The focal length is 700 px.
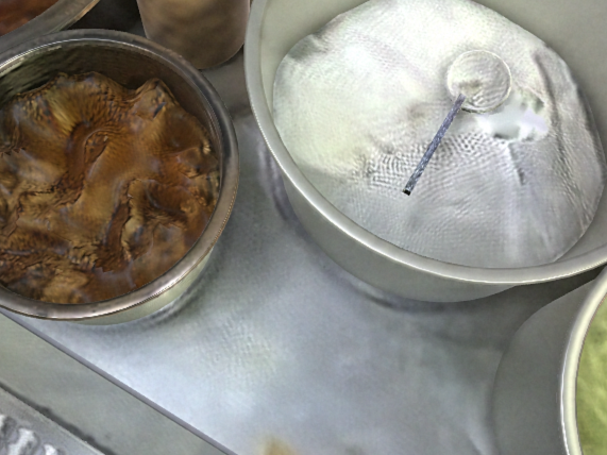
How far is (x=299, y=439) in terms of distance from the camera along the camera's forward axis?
0.341 metres

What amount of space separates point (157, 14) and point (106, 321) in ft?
0.513

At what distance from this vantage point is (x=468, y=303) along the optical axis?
0.368 m

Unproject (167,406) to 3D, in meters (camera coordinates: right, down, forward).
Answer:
(-0.067, 0.088, 0.342)

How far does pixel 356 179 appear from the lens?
359 millimetres

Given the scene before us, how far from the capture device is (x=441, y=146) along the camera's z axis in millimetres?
369

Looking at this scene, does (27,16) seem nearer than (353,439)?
No

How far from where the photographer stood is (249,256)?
369mm

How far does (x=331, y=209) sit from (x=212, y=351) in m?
0.122

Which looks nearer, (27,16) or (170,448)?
(27,16)

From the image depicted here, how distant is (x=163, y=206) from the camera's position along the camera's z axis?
339mm

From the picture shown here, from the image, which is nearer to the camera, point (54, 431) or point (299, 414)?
point (299, 414)

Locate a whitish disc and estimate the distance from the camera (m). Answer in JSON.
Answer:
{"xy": [476, 78], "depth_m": 0.372}

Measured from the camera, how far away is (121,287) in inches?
12.36

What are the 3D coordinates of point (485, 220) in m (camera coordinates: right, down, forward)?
(0.089, -0.003, 0.347)

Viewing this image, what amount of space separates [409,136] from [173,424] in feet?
2.778

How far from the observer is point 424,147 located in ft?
1.213

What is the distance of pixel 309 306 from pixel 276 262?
0.029m
